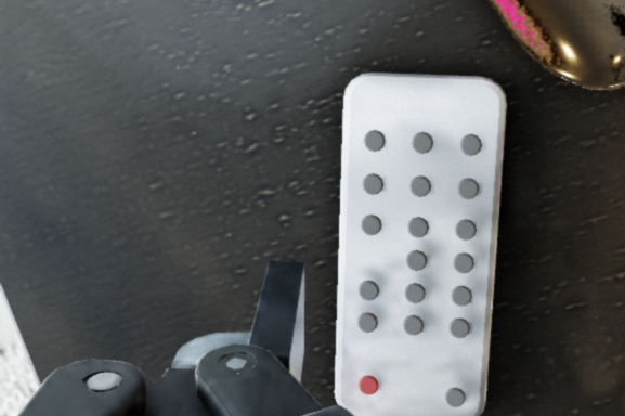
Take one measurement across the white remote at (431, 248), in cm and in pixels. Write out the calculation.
Actual span ≈ 4.4 cm
Opposite edges: (339, 244), (496, 251)
Span in pixels = sqrt((496 - 339)^2 + (251 - 244)^2) = 157 px
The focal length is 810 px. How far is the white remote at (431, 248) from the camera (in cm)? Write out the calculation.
Depth = focal length * actual span / span in pixels = 810 * 4.4 / 157 = 22.7 cm
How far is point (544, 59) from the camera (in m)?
0.214
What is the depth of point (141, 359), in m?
0.251
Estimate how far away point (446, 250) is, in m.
0.225
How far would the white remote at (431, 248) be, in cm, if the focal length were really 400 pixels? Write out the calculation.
Depth = focal length * actual span / span in pixels = 400 * 4.4 / 157 = 11.2 cm
